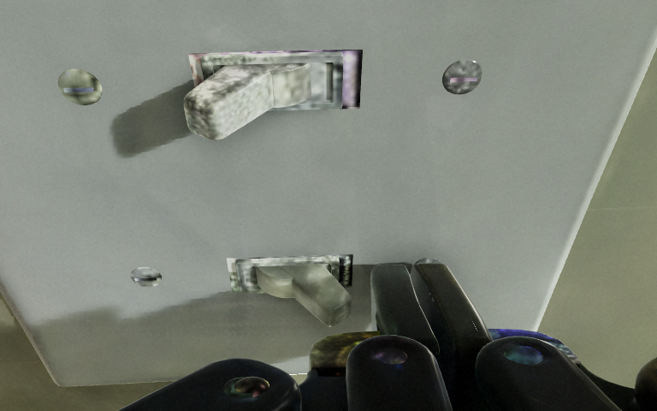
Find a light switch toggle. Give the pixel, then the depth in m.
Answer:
[279, 280], 0.113 m

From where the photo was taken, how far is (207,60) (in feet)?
0.271

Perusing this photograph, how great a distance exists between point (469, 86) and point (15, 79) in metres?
0.071

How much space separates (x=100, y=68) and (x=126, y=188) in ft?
0.080

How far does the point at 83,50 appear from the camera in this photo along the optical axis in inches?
3.20

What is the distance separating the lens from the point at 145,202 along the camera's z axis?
10.3 cm

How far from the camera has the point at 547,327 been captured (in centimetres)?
14.3

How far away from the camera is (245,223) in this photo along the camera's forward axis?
108 millimetres

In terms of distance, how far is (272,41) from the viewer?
82mm

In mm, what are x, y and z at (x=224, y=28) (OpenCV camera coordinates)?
(-15, -26, 81)

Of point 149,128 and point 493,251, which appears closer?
point 149,128

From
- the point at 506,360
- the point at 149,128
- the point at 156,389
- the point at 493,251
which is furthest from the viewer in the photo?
the point at 156,389

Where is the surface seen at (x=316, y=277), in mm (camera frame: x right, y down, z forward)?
(-2, 15, 113)

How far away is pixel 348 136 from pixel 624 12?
4.6 centimetres

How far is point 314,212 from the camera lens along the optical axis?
4.22 inches

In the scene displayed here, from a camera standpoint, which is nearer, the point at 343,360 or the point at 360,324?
the point at 343,360

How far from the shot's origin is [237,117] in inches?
3.15

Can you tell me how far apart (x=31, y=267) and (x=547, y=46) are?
0.105 m
